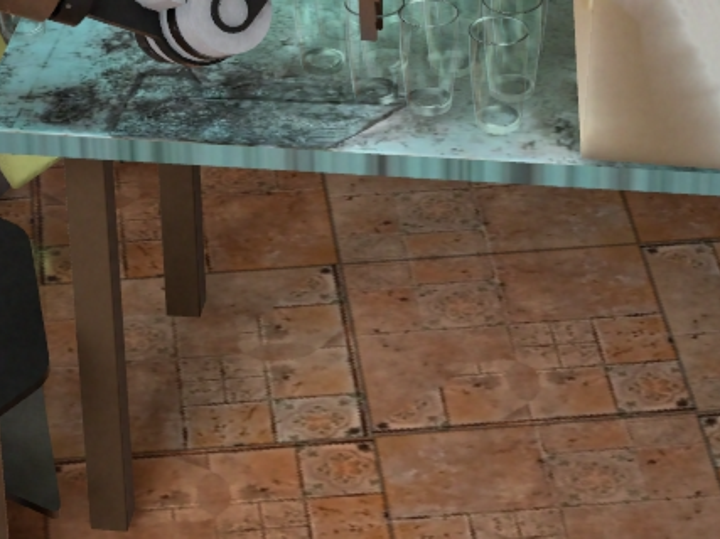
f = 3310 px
> What's the extra depth of pixel (188, 297) beyond pixel (2, 517)? Roughly is fine. Answer in a sentence.
Along the depth axis, pixel (188, 297) lies beyond pixel (2, 517) by 2 ft.
> What's the extra depth of pixel (90, 327) beyond pixel (241, 48)? Roughly is fine. Answer in a sentence.
Along the depth axis, pixel (90, 327) lies beyond pixel (241, 48) by 2 ft.
> What distance separates the clear glass container located at (429, 46) from the camera? Roughly is fine. Answer in a sentence.
The picture puts the clear glass container located at (429, 46) at a depth of 11 ft.
> does pixel (17, 275) sit further than 5 ft away from the lens
Reply YES or NO.
YES
